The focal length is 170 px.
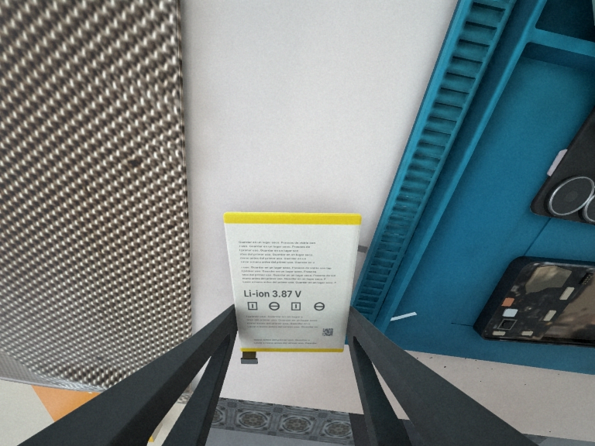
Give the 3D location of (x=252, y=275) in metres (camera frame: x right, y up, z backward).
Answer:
(-0.023, -0.027, -0.089)

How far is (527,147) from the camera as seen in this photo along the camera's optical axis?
0.325ft

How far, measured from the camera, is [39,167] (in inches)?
4.19

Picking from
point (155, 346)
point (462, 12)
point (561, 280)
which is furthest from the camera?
point (155, 346)

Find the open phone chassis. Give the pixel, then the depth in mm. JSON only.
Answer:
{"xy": [565, 306], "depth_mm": 131}

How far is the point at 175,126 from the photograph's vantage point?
9.7 cm

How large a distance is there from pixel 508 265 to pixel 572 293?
5.2cm

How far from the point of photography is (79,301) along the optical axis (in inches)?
5.59

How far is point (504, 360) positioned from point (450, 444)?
218 mm

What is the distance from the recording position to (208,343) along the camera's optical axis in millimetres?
68

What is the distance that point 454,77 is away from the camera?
0.288ft

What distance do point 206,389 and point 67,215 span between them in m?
0.146

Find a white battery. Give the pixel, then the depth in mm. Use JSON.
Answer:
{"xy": [304, 284], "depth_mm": 91}

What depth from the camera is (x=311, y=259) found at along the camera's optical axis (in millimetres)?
86

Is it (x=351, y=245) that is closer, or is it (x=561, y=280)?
(x=351, y=245)

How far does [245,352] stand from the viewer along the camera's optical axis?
10.6cm

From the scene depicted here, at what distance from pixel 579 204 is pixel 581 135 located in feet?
0.139

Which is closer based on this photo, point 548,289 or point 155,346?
point 548,289

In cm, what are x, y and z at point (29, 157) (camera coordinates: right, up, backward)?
(-16.2, 4.0, -10.4)
